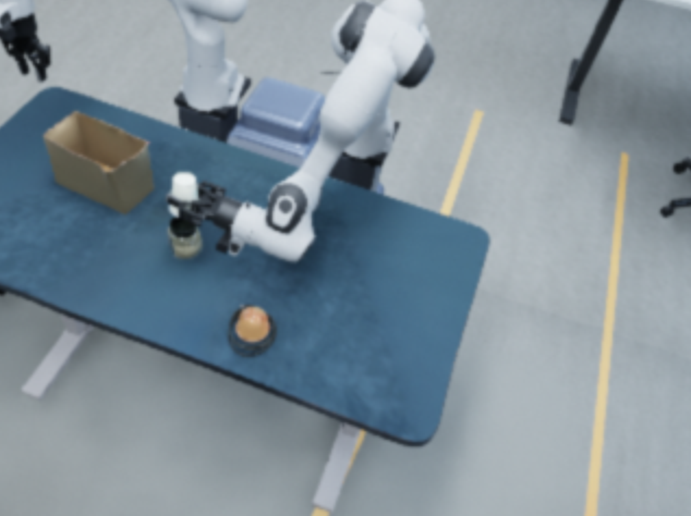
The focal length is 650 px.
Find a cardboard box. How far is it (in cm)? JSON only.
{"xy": [125, 175], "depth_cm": 163.5}
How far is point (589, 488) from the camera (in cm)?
219.5
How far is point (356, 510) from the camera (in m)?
2.074
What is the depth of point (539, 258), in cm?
281.4
